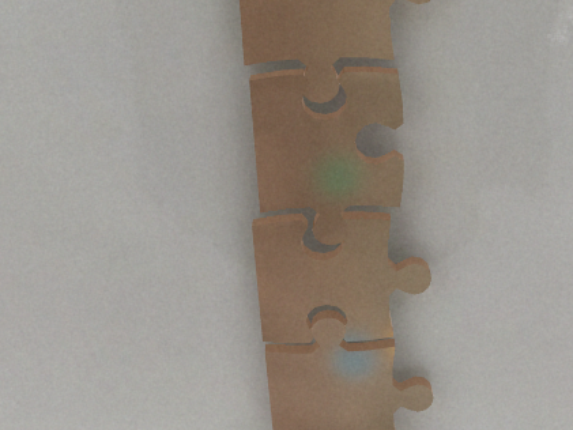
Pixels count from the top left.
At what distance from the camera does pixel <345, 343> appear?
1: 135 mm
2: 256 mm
1: 135 mm
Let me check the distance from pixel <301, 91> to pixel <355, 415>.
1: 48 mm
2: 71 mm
1: 48 mm
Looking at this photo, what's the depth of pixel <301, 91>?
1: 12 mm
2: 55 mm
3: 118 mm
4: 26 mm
3: 118 mm
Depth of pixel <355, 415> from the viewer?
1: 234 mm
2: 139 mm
2: 139 mm
